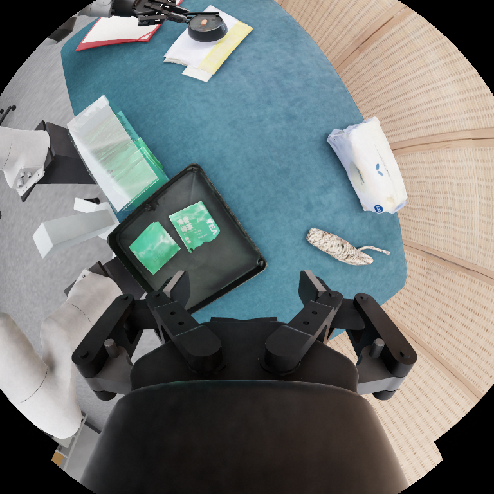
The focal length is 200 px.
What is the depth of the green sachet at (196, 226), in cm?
44.1
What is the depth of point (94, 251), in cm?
109.6
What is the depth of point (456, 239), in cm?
50.8
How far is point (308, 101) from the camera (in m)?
0.378
